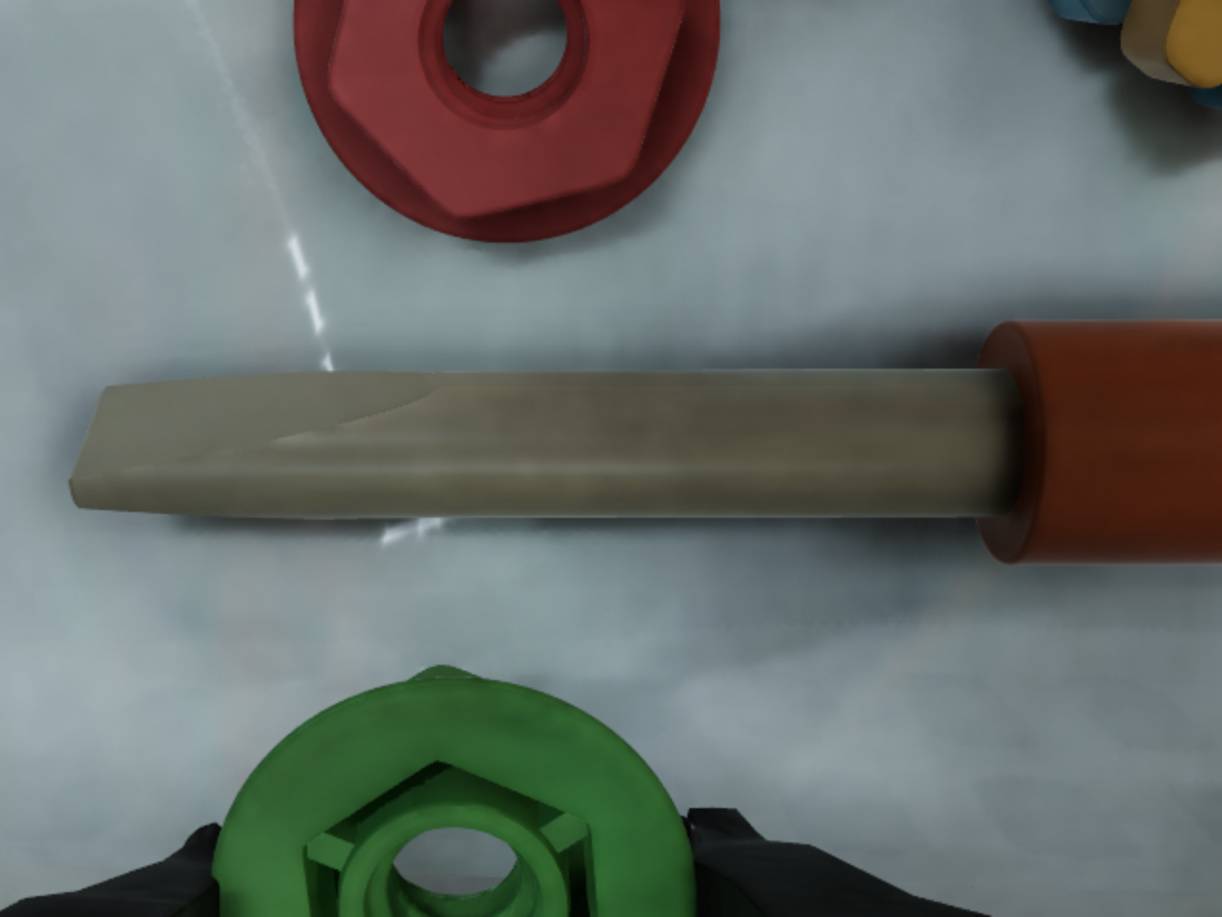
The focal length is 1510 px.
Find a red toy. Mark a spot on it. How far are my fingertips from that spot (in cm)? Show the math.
Where the fingertips would meet: at (468, 861), depth: about 12.2 cm
Red toy: at (608, 119), depth: about 11.4 cm
Forward = object depth - fingertip depth = 11.4 - 12.2 = -0.8 cm
Right of the fingertips: about 1.1 cm
Down from the fingertips: about -5.8 cm
Total distance = sqrt(forward^2 + right^2 + down^2) = sqrt((-0.8)^2 + 1.1^2 + (-5.8)^2) = 6.0 cm
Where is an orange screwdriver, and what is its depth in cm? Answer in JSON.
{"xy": [1083, 415], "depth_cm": 11.5}
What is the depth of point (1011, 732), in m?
0.146
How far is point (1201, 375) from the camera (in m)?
0.116
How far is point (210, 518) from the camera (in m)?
0.140
